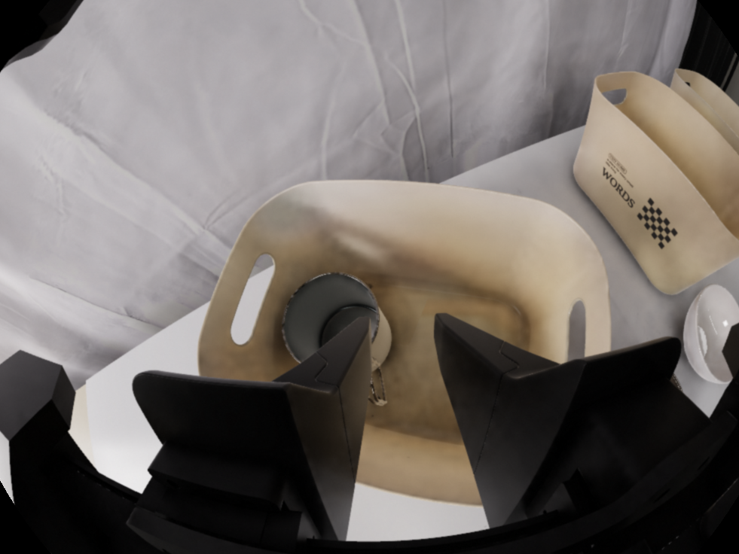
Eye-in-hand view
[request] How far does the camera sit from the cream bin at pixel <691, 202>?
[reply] 137 millimeters
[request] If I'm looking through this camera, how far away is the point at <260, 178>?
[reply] 337 millimeters
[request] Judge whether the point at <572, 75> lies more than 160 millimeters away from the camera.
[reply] Yes
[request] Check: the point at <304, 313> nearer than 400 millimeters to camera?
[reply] Yes
